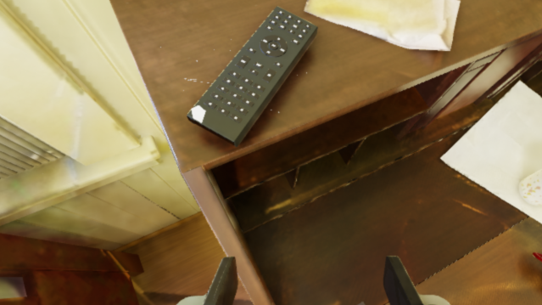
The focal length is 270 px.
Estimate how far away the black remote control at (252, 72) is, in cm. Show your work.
Actual span: about 5.3 cm
Edge pixels: (232, 58), (277, 91)
Span in pixels = sqrt((277 - 232)^2 + (91 - 58)^2) = 56 px
Distance = focal length * actual span / span in pixels = 270 * 5.3 / 56 = 25.6 cm
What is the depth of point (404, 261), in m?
0.493
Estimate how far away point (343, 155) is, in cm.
51.7
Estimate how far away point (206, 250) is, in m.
1.249
